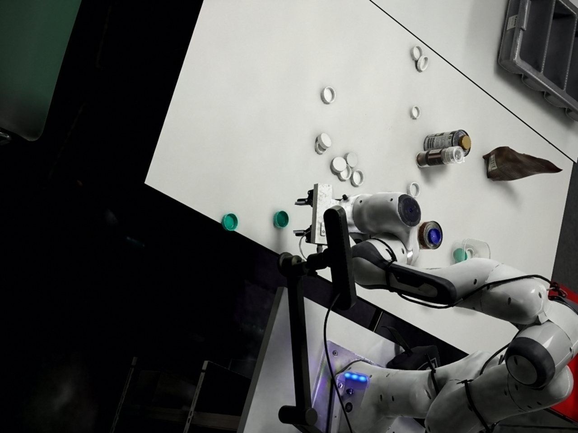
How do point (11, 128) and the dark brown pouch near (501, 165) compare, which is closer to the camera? point (11, 128)
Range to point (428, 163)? 2.87 m
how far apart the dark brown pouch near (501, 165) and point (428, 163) 0.30 m
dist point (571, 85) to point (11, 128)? 1.83 m
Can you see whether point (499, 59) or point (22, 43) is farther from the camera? point (499, 59)
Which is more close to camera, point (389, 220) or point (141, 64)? point (389, 220)
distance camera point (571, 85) 3.37 m
